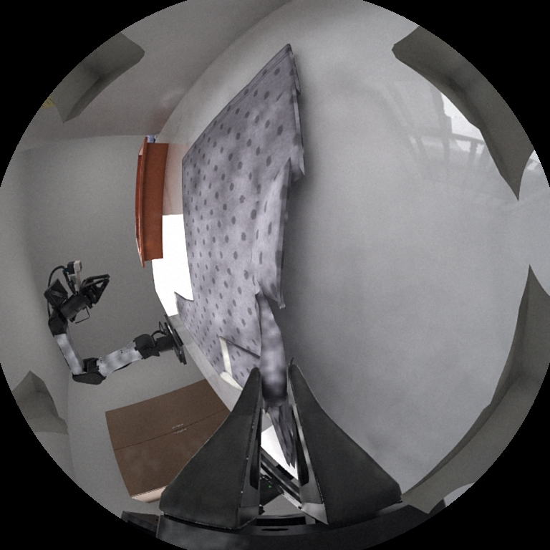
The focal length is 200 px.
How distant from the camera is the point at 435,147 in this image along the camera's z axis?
62 millimetres

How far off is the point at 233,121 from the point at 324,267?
187 mm

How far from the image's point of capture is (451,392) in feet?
0.23

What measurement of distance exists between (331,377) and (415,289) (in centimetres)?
9.5

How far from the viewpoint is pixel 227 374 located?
295 mm

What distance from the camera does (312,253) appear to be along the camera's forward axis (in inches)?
5.37

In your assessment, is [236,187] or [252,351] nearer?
[236,187]

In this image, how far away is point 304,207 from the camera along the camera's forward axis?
0.13 meters

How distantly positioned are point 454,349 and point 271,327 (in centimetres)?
10.3

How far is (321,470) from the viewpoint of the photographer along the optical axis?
0.03 metres

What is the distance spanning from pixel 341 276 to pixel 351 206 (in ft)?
0.15

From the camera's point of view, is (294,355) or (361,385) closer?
(361,385)

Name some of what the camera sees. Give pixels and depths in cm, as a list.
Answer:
- tub (148,207): 46.0 cm

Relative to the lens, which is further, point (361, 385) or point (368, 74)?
point (361, 385)

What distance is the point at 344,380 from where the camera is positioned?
0.430 ft

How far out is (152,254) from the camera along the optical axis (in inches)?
20.76

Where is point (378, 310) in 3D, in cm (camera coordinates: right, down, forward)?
(6.1, 2.1, 10.6)

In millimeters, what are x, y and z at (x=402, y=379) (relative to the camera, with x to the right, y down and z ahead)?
(81, 66, 95)
